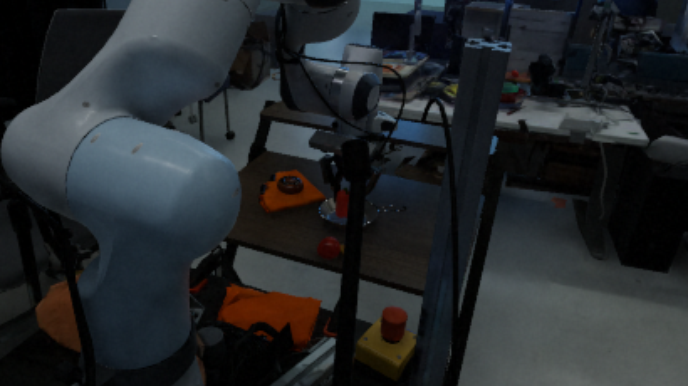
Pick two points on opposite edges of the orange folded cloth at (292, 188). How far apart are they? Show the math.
Actual size: about 14.1 cm
Edges: (258, 196), (312, 184)
Size in the image = sqrt((312 - 258)^2 + (196 - 184)^2) = 55 px
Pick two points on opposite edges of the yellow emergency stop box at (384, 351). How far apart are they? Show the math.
Actual size: about 11.8 cm
Edges: (379, 384), (392, 305)
Size in the image = sqrt((392 - 379)^2 + (384 - 305)^2) = 80 px
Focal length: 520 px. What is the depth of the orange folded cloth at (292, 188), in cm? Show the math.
Distance from the camera = focal length * actual size / size in the image = 520 * 14.1 / 55 = 133.3 cm
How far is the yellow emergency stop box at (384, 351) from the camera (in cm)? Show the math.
Distance from the camera = focal length * actual size / size in the image = 520 * 11.8 / 80 = 76.7 cm
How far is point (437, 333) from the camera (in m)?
0.626
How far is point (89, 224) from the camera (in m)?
0.447
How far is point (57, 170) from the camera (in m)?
0.447
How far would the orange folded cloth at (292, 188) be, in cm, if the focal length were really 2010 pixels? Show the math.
Distance from the camera = focal length * actual size / size in the image = 2010 * 14.1 / 55 = 515.3 cm
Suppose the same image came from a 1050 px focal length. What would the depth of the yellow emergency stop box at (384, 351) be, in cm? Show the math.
Distance from the camera = focal length * actual size / size in the image = 1050 * 11.8 / 80 = 154.9 cm
